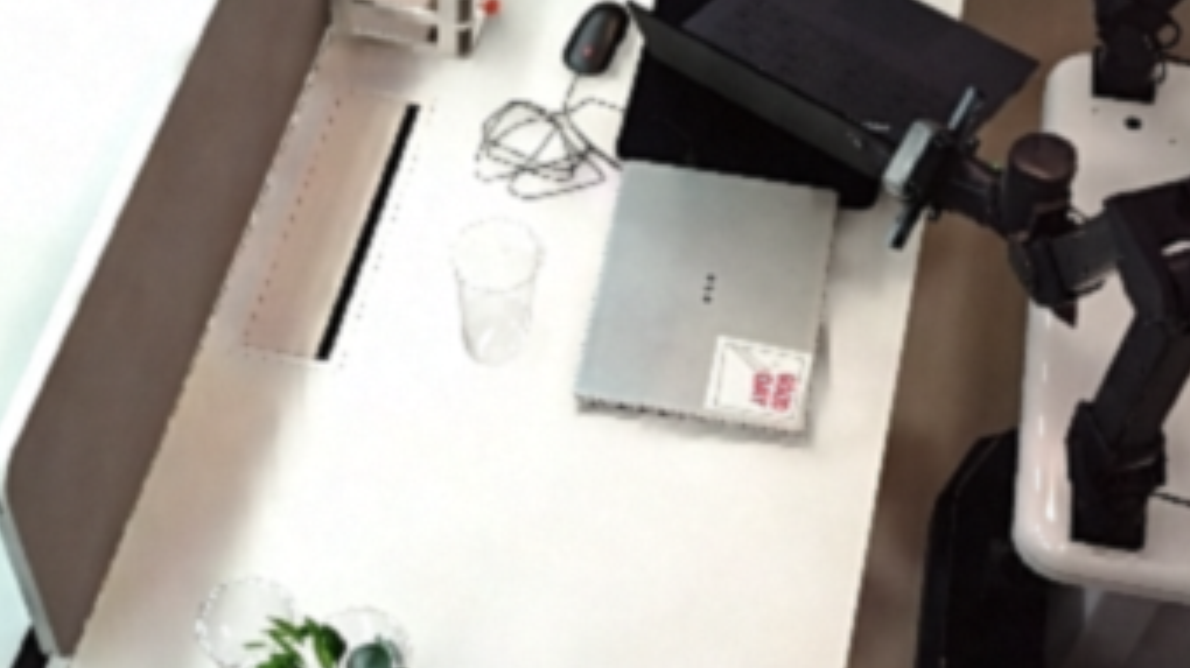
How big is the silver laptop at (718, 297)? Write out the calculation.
Real span ≈ 23.2 cm
Endpoints: (599, 278), (821, 315)
Span in the image = √((821 - 599)² + (315 - 278)²) = 225 px
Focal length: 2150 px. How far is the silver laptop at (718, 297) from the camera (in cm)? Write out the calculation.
Distance = focal length · real span / span in the image = 2150 · 23.2 / 225 = 221.7 cm
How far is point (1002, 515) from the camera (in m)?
2.798
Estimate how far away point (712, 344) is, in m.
2.196
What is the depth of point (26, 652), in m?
2.022
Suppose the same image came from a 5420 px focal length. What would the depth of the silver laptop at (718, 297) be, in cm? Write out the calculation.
Distance = focal length · real span / span in the image = 5420 · 23.2 / 225 = 558.9 cm
